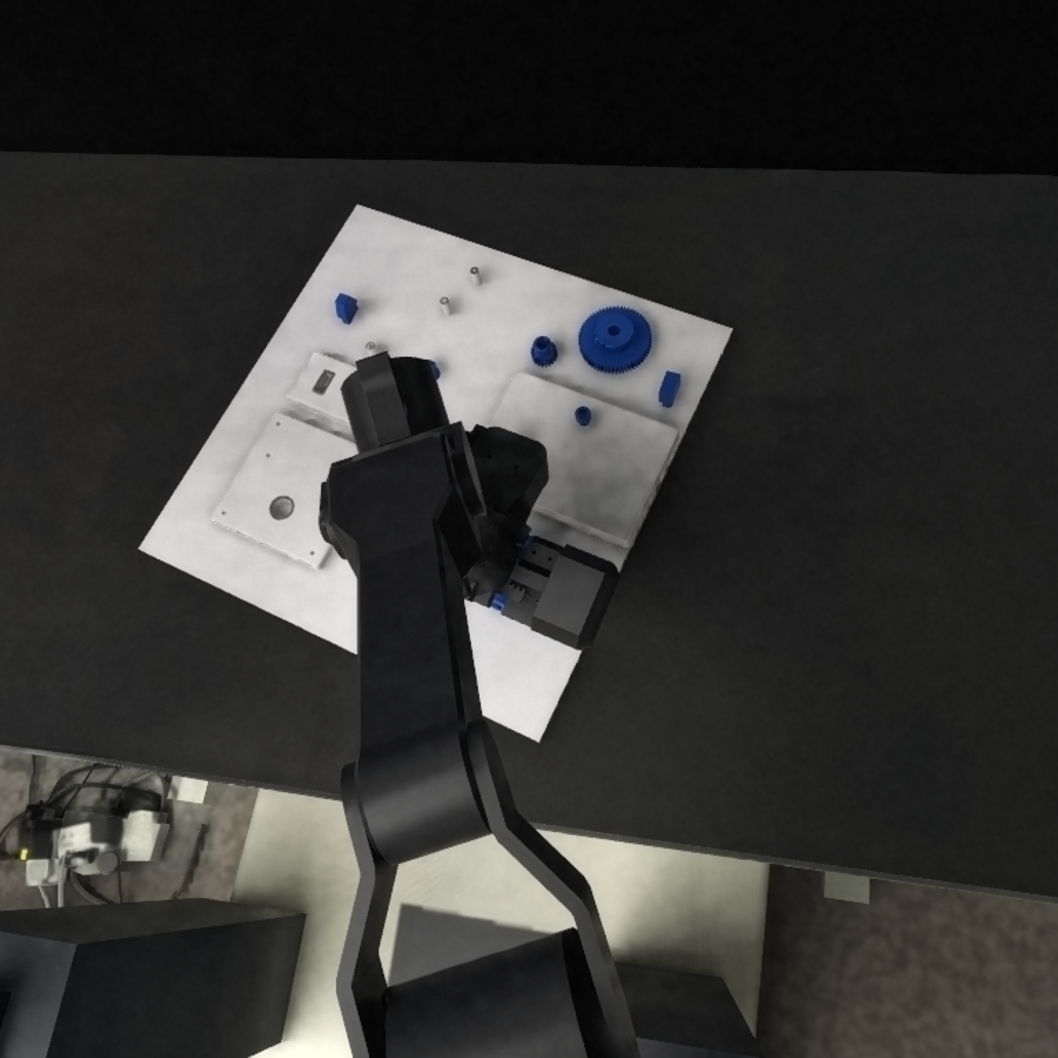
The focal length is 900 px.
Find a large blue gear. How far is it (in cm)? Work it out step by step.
Location: (630, 340)
Edges: (578, 340), (651, 340)
Apparent size = 651 - 578 = 73 px
Physical size ~ 6.2 cm
Distance = focal length * physical size / apparent size = 900 * 6.2 / 73 = 76.4 cm
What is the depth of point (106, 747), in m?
0.720
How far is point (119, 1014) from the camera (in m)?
0.731
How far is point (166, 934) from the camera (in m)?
0.792
